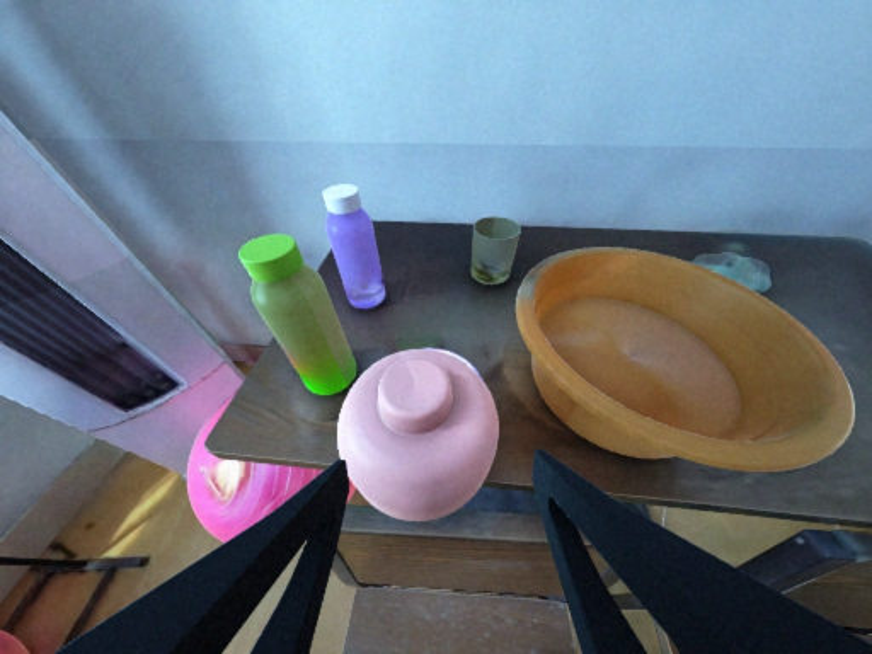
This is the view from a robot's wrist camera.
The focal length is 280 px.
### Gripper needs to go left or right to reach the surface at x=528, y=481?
Right.

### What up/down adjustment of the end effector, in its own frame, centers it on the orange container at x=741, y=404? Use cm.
9.4 cm down.

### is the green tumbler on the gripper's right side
Yes.

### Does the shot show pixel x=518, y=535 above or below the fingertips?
Below.

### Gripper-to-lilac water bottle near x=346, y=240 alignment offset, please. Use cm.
12.8 cm left / 7.6 cm up.

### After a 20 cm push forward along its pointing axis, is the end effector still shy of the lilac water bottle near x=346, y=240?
Yes.

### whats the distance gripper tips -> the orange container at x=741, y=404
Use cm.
39.3 cm.

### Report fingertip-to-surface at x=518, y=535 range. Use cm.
25.0 cm.

